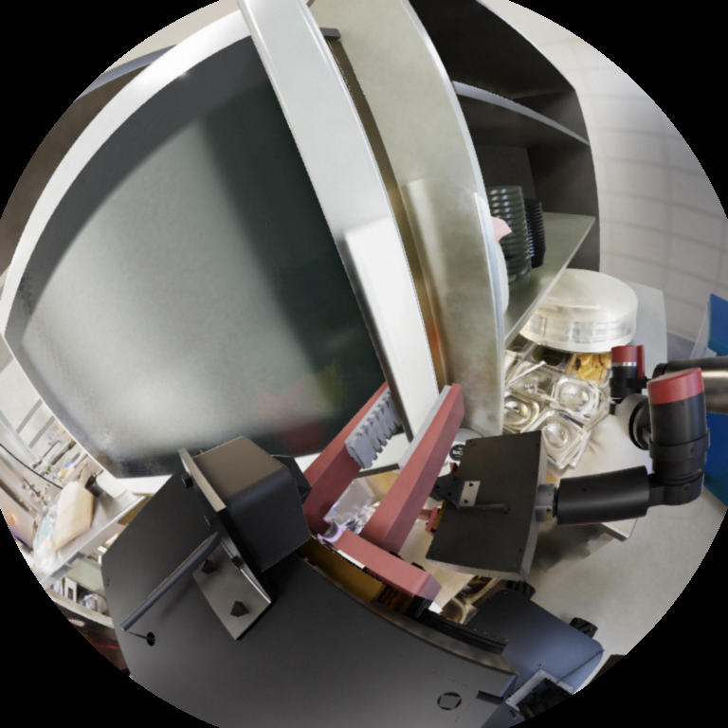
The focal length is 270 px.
- In this picture, how far from the camera is the lid at (x=572, y=385)?
- 0.722 m
- Farther one, the spot at (x=113, y=455) or the spot at (x=508, y=357)?
- the spot at (x=508, y=357)
- What's the camera depth reading for the spot at (x=167, y=447)?
- 0.172 m
- What's the distance from my viewpoint to the spot at (x=497, y=227)?
- 0.400 m
- Relative to the camera, is the spot at (x=544, y=490) farther off than the spot at (x=488, y=469)?
- no
- How much distance separates the camera from the spot at (x=456, y=88)?
- 0.219 m
